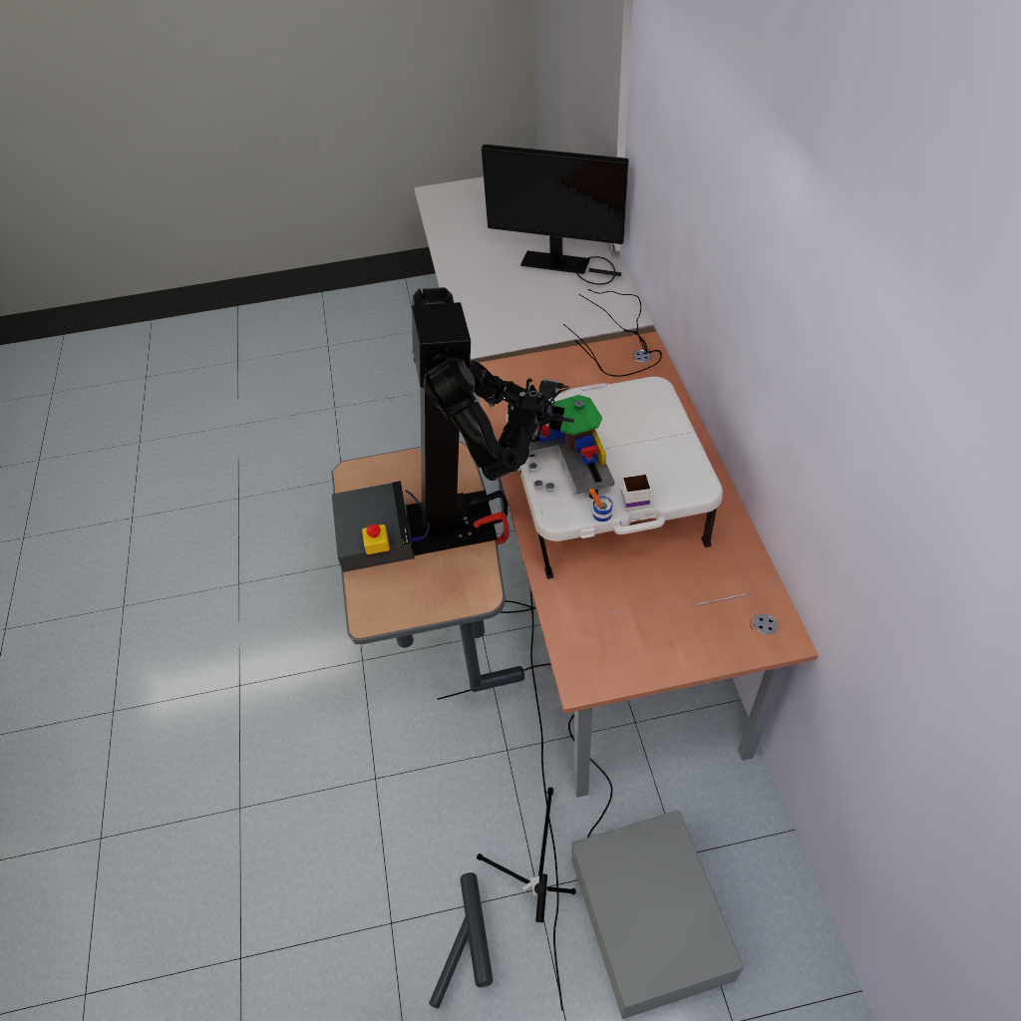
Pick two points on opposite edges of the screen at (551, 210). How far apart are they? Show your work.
Actual span ≈ 54.1 cm
Opposite edges: (485, 204), (626, 217)
Apparent span = √((626 − 485)² + (217 − 204)²) = 142 px
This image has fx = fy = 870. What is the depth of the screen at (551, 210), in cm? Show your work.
Depth = focal length × actual span ÷ apparent span = 870 × 54.1 ÷ 142 = 331.5 cm
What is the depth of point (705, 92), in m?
2.33
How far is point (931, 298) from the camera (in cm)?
152.6
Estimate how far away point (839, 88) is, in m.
1.69
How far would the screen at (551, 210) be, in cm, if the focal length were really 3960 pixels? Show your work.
Depth = focal length × actual span ÷ apparent span = 3960 × 54.1 ÷ 142 = 1508.7 cm
